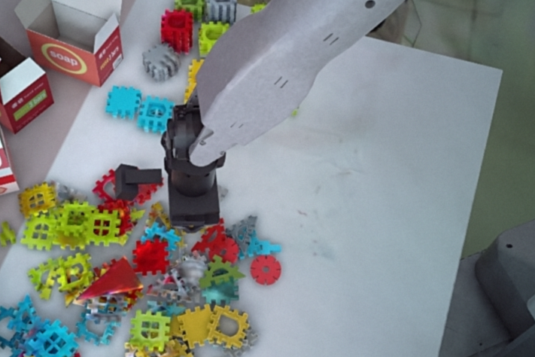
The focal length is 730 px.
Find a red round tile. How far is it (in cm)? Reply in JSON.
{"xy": [270, 263], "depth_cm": 104.7}
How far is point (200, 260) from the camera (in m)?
1.041
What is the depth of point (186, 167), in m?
0.926
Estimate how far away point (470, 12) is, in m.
1.937
